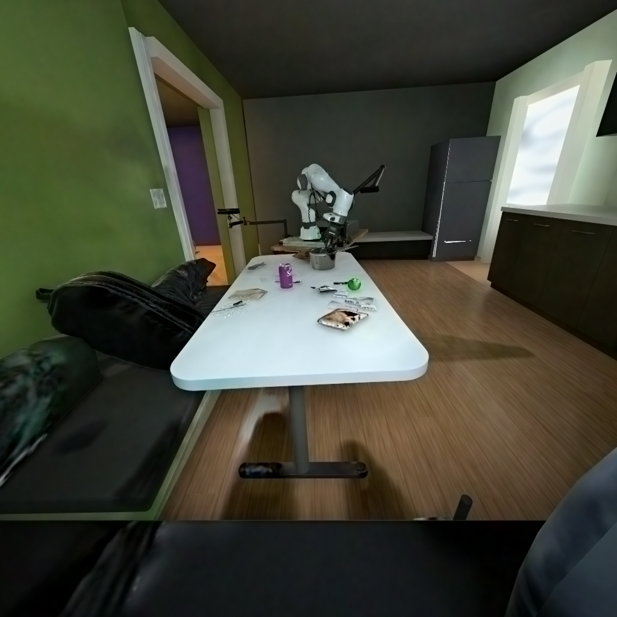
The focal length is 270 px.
[request] Quick one: the silver pot at pixel column 325, row 263 or point column 120, row 338, which is farther out from the camera?
[1] point column 120, row 338
[2] the silver pot at pixel column 325, row 263
[reply] [2] the silver pot at pixel column 325, row 263
[request] Determine whether point column 275, row 474 is positioned at a distance of less than 92 centimetres from the camera.
[1] No
[2] Yes
[reply] [1] No
[request] What's the distance to the crumpled snack bag at pixel column 345, row 320 from the camera position?
[1] 53.8 centimetres
[2] 96.7 centimetres
[3] 29.9 centimetres
[4] 173.8 centimetres
[reply] [2] 96.7 centimetres
[request] Q: distance between the crumpled snack bag at pixel column 345, row 320 and the silver pot at pixel column 325, row 263?
[1] 359.0 centimetres
[2] 73.8 centimetres
[3] 211.9 centimetres
[4] 125.0 centimetres
[reply] [2] 73.8 centimetres
[request] Let me know the depth of the black backpack at pixel column 131, row 313.
[1] 221.4 centimetres
[2] 149.9 centimetres
[3] 101.5 centimetres
[4] 68.7 centimetres
[reply] [3] 101.5 centimetres
[request] Point column 283, row 508 is how far from the camera?
[1] 239.6 centimetres
[2] 112.1 centimetres
[3] 52.4 centimetres
[reply] [2] 112.1 centimetres
